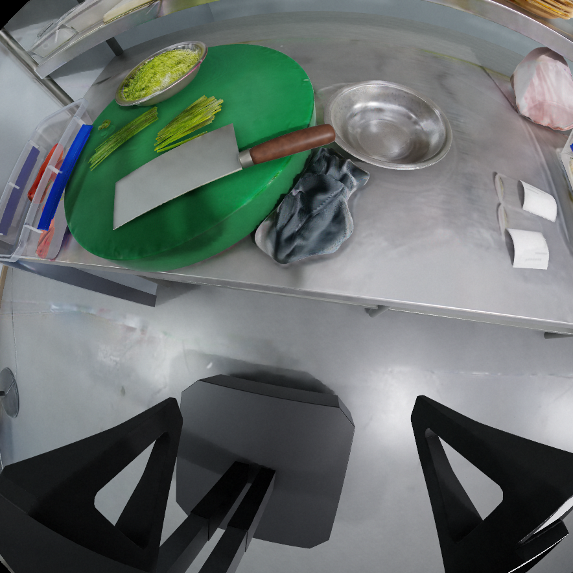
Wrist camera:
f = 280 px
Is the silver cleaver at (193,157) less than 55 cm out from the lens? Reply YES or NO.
YES
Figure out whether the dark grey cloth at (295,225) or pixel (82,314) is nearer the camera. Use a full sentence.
Between pixel (82,314) and the dark grey cloth at (295,225), the one more in the foreground is the dark grey cloth at (295,225).
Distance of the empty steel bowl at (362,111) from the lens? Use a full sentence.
The empty steel bowl at (362,111) appears at a camera distance of 37.9 cm.
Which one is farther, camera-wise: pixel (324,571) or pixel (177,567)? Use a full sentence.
From the camera's viewpoint, the farther of pixel (324,571) and pixel (177,567) is pixel (324,571).
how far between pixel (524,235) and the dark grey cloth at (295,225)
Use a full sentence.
Taking depth into account, pixel (524,235) and the dark grey cloth at (295,225) are 34.4 cm apart.
